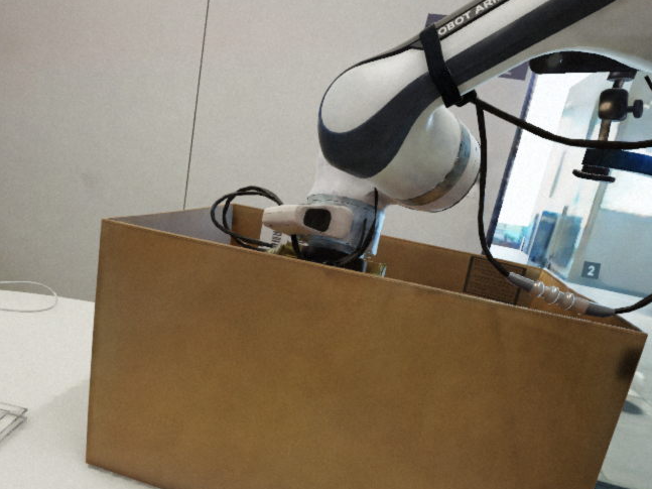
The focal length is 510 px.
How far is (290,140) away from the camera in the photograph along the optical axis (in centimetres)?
202.7

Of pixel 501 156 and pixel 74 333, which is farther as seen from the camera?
pixel 501 156

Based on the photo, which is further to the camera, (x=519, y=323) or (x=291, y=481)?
(x=291, y=481)

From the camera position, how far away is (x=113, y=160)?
7.125 ft

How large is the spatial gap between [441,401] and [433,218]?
5.192 ft

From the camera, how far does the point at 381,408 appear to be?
0.43 meters

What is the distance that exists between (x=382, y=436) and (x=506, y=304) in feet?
0.50

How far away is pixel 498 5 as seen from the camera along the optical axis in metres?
0.40

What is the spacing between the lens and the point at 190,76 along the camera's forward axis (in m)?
2.07

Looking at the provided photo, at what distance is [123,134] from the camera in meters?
2.15

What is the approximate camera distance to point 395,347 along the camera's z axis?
1.406 feet

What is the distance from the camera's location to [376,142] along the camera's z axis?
43.2cm

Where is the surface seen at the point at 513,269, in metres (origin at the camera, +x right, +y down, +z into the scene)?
(0.264, 0.039, 0.756)

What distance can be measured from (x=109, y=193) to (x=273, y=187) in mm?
756

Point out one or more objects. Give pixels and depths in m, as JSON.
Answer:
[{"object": "brown cardboard box", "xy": [322, 418], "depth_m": 0.444}]

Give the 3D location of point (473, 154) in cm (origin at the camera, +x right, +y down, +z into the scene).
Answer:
(13.8, -8.3, 51.2)

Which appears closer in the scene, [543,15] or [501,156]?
[543,15]

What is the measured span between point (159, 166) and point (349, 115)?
6.105 ft
